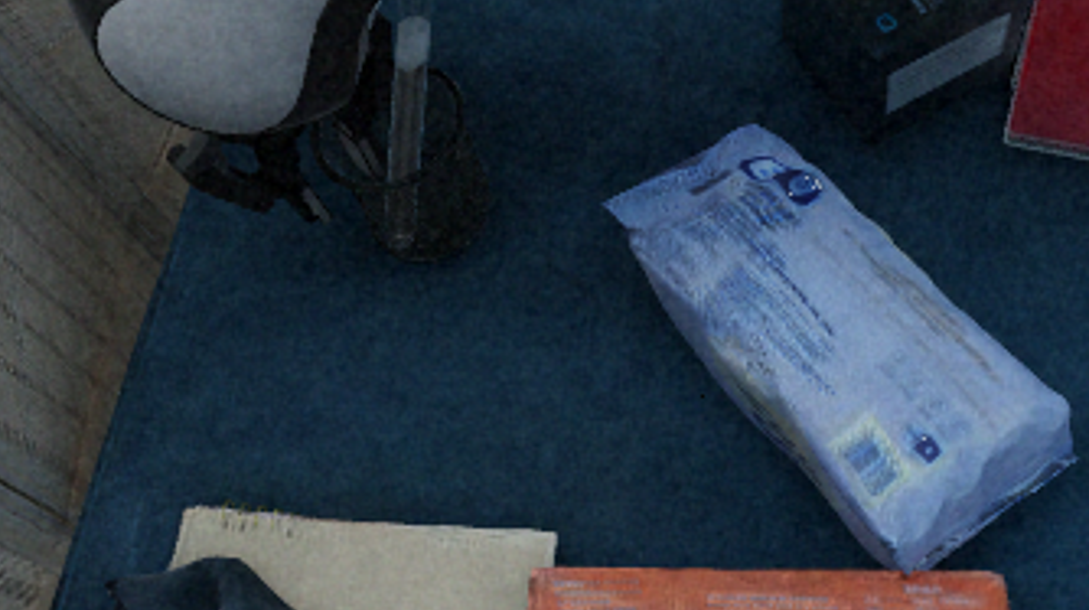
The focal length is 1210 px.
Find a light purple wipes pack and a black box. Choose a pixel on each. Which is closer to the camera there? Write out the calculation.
Light purple wipes pack: pixel (979, 425), depth ≈ 54.8 cm
Black box: pixel (943, 21), depth ≈ 67.5 cm
Compare the depths: 54.8 < 67.5
Closer: light purple wipes pack
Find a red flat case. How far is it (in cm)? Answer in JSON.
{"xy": [1087, 115], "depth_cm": 71.8}
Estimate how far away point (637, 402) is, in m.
0.693
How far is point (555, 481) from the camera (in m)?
0.679
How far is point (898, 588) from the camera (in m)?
0.570
